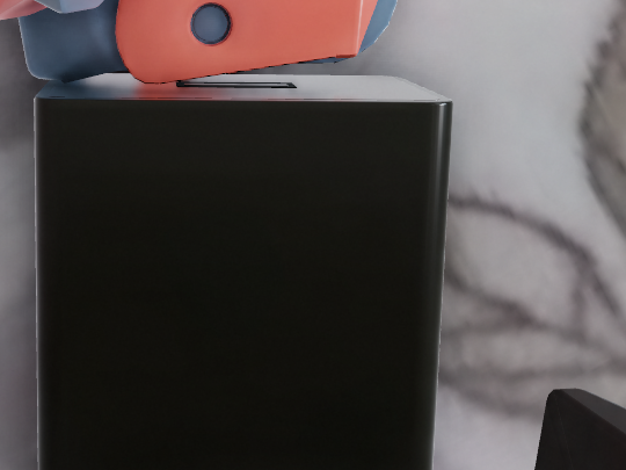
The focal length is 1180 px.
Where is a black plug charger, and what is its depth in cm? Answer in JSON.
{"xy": [246, 397], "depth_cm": 11.7}
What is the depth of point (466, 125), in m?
0.142
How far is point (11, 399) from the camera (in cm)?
14.8
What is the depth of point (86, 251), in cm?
11.5
